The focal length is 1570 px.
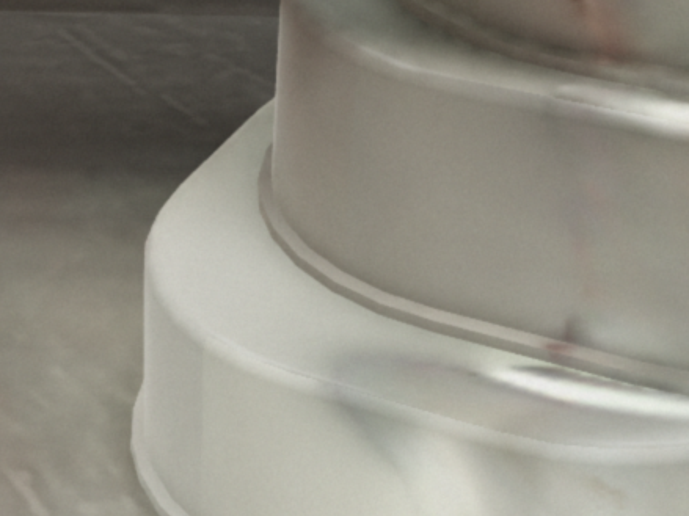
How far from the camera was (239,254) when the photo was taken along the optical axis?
1.339ft

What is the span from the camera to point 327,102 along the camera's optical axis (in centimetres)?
38.0

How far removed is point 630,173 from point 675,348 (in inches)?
1.74

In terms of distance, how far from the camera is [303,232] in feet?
1.33

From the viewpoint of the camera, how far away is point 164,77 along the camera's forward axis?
64.0 centimetres

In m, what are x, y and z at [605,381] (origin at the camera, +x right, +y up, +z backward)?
(0.060, -0.029, -0.366)

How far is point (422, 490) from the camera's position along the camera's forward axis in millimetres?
366

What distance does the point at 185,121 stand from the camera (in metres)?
0.61

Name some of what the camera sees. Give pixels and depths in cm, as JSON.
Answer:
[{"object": "rounded container", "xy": [344, 488], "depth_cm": 37.6}]

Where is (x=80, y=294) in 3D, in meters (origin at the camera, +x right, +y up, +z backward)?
(-0.086, -0.012, -0.508)

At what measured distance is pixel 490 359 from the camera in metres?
0.37

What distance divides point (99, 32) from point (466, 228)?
348mm

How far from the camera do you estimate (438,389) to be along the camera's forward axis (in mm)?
362
